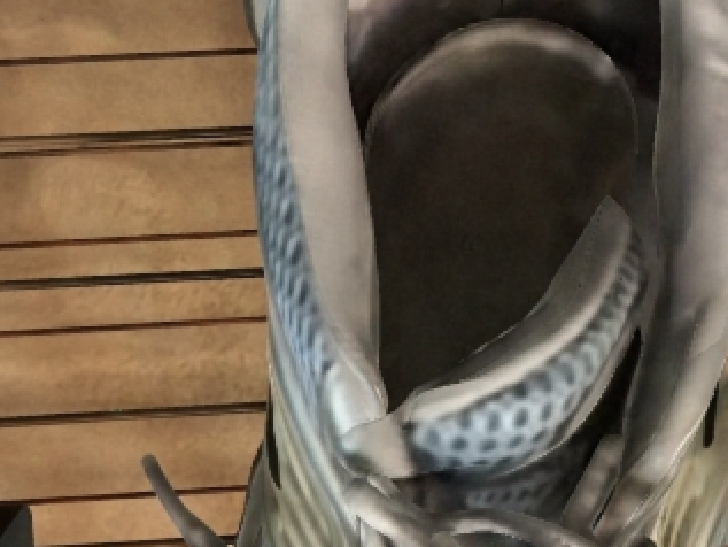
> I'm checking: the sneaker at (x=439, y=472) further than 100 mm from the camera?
Yes.
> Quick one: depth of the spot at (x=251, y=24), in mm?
266
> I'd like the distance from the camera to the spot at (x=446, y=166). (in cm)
25.4
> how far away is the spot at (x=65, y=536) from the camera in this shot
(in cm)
64.5
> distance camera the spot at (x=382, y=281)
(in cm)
25.7
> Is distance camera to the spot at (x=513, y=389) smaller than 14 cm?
No.
